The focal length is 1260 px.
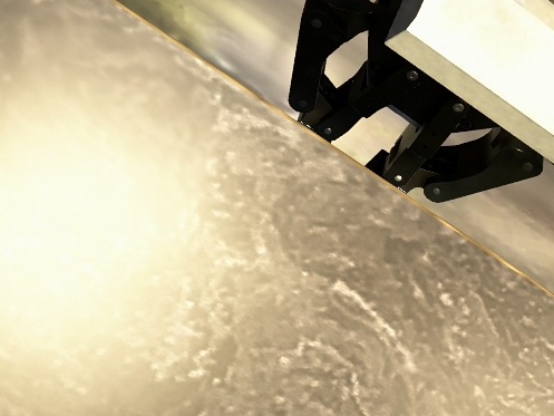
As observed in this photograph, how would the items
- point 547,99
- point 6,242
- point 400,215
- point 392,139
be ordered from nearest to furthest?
point 547,99 < point 6,242 < point 400,215 < point 392,139

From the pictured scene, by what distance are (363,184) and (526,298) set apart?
94 millimetres

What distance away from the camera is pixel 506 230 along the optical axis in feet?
5.032

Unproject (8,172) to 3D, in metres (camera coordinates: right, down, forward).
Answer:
(-0.105, -0.014, 0.497)

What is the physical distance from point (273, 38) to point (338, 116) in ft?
2.847

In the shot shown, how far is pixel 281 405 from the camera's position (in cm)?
53.2

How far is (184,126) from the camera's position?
52.1 centimetres

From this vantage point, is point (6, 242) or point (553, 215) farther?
point (553, 215)

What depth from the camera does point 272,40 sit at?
1.441m

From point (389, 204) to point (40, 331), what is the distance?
0.521 feet

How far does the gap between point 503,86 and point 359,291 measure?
0.131 metres

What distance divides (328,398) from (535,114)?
0.159 m

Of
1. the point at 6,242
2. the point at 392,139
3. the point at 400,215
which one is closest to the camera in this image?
the point at 6,242

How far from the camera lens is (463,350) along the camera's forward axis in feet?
1.838

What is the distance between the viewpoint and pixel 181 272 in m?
0.519

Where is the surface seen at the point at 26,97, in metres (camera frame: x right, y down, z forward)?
(-0.099, -0.044, 0.500)

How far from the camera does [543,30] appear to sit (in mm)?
463

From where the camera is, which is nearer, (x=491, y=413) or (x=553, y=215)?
(x=491, y=413)

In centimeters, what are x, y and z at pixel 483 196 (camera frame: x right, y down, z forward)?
(24.9, -1.3, 152.4)

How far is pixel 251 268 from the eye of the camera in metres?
0.529

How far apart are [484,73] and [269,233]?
0.420ft

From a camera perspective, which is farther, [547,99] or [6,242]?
[6,242]

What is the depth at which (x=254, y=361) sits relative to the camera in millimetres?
529
